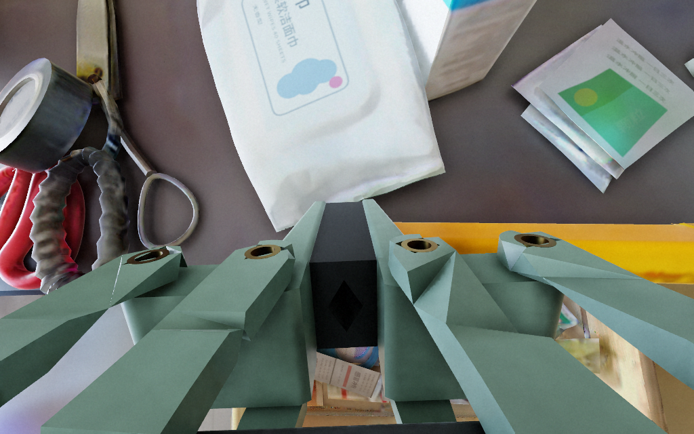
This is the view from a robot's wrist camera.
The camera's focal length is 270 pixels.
| the red striped sachet located at 336,390 distance from the white green sachet located at 610,91 (centimetres) | 46.6 |
| deeper object, the large scissors located at 106,52 vs the dark tape roll located at 51,121 | large scissors |
| which farther the red striped sachet located at 336,390 or the surface at 15,260 | red striped sachet located at 336,390 |
| the white green sachet located at 610,91 distance from viewpoint (centimetres) | 13.7 |
| the large scissors located at 106,52 to the dark tape roll located at 51,121 straight line (centimetres) | 7.1 |
